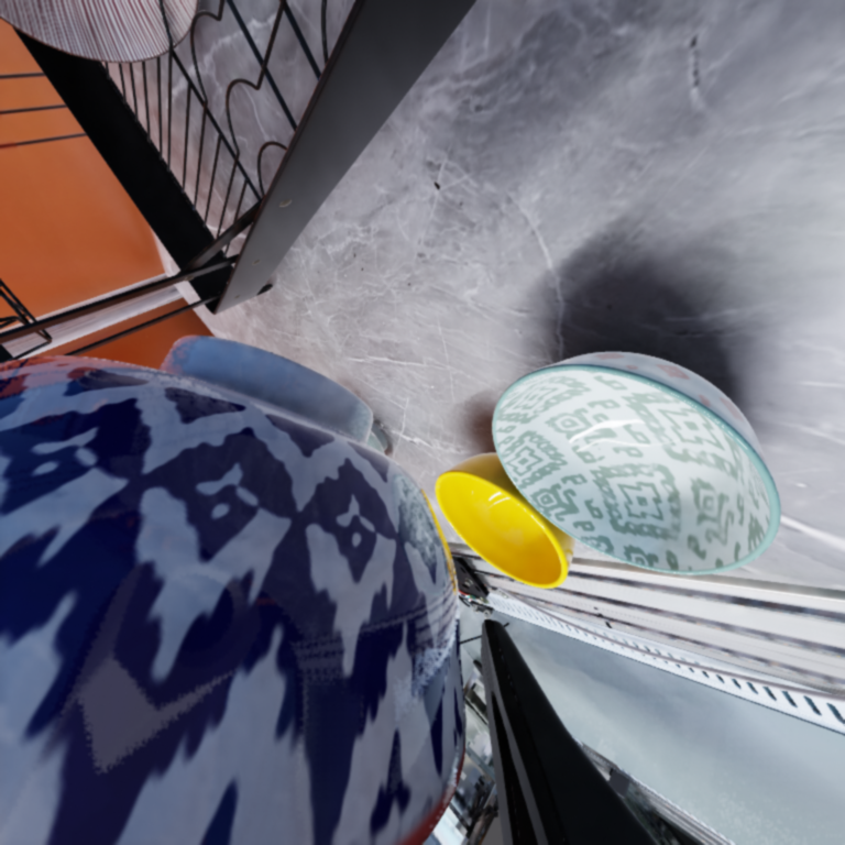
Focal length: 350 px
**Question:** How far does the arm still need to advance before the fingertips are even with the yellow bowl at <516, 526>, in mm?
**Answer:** 183 mm

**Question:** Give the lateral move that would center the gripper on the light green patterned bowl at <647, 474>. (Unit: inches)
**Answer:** right 4.9 in

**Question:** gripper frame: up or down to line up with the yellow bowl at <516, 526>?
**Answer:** down

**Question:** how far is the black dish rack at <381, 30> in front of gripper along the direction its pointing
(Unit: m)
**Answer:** 0.080 m

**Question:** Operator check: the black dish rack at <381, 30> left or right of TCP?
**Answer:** left

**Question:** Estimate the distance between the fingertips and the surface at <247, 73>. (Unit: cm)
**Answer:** 36.1 cm

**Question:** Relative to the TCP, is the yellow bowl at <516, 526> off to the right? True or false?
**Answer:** true

